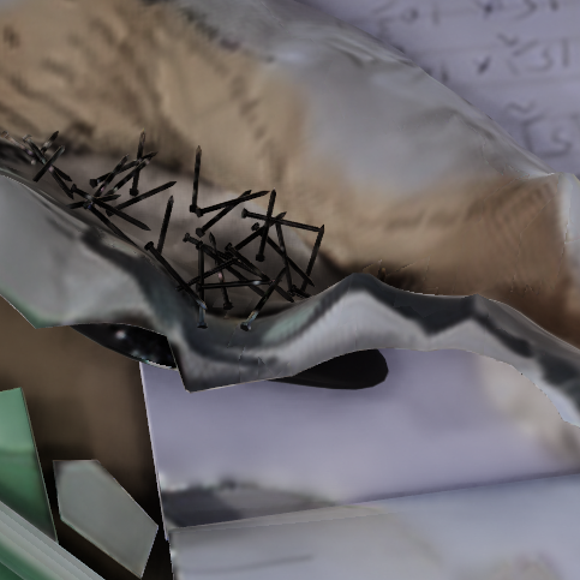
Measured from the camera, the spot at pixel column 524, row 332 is 10.6 in away.
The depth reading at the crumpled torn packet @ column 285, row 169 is 12.2 in.
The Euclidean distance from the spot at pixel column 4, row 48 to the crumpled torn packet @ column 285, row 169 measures 2.3 in.
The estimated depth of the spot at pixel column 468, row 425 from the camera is 12.6 in.
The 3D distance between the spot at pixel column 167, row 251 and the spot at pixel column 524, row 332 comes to 2.7 in.
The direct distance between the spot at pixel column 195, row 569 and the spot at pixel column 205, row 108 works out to 3.4 in.
